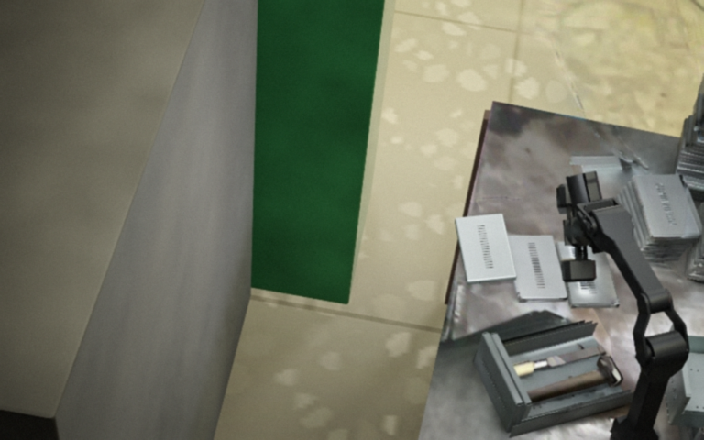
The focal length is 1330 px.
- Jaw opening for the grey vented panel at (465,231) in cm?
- Around 11 cm
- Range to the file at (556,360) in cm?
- Around 267 cm
